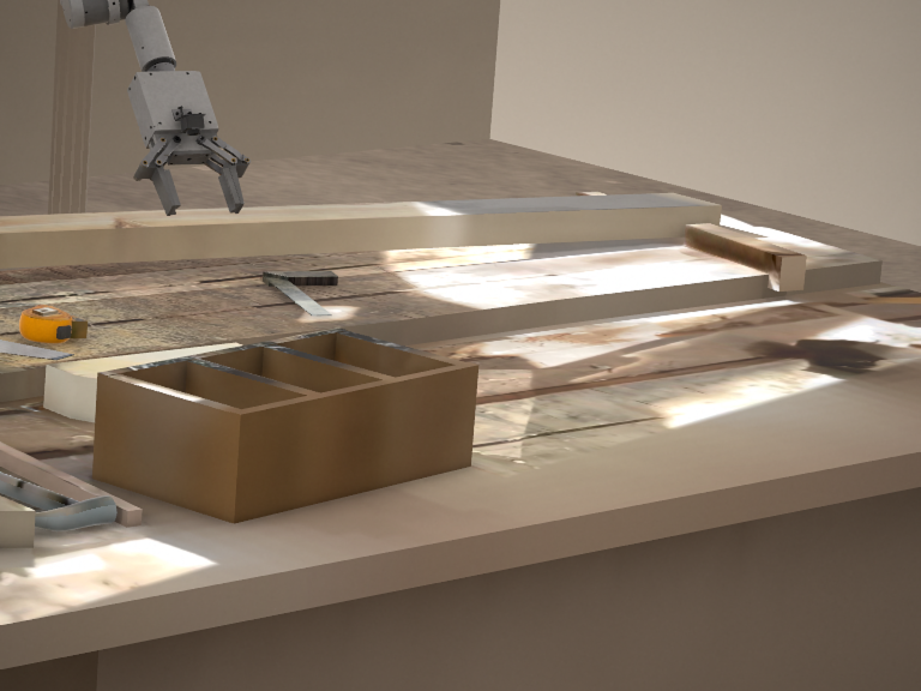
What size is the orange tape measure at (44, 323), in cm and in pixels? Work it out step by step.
Actual size ≈ 8.4 cm
Endpoints: (19, 323), (87, 323)
Size in pixels = 87 - 19 = 68 px
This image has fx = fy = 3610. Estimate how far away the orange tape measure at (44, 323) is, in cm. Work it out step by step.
Distance from the camera = focal length · actual size / size in pixels = 3610 · 8.4 / 68 = 445.9 cm
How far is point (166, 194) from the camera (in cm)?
454.5
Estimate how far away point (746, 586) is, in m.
4.33
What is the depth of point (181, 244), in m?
4.77
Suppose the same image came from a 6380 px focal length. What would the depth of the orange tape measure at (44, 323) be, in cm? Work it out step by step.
Distance from the camera = focal length · actual size / size in pixels = 6380 · 8.4 / 68 = 788.1 cm
